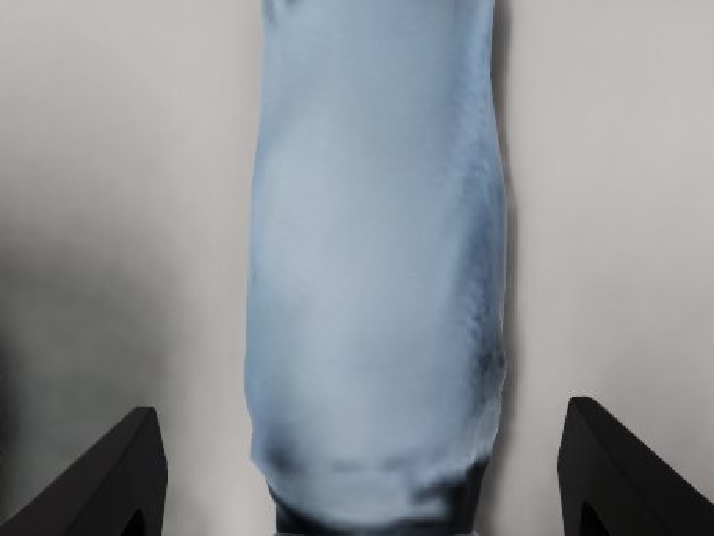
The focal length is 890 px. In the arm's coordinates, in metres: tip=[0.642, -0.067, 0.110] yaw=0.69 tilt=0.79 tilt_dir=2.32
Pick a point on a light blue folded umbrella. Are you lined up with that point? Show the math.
Light blue folded umbrella: pixel (384, 86)
Going straight down, the gripper lands at: (376, 437)
Gap right in the picture ≈ 0.002 m
Gap up in the picture ≈ 0.071 m
Picture right, in the arm's axes = (cos(yaw), sin(yaw)) = (cos(0.69), sin(0.69)) = (0.771, 0.637)
Picture up, in the arm's axes = (-sin(yaw), cos(yaw)) = (-0.637, 0.771)
Move = gap right × picture right + gap up × picture up = 0.002 × (0.771, 0.637) + 0.071 × (-0.637, 0.771) = (-0.044, 0.056) m
Target = tip + move = (0.642, -0.067) + (-0.044, 0.056) = (0.598, -0.011) m
Distance to move = √((-0.044)² + 0.056²) = 0.071 m
Lined up (within 0.02 m)? 0.071 ≥ 0.02, so no
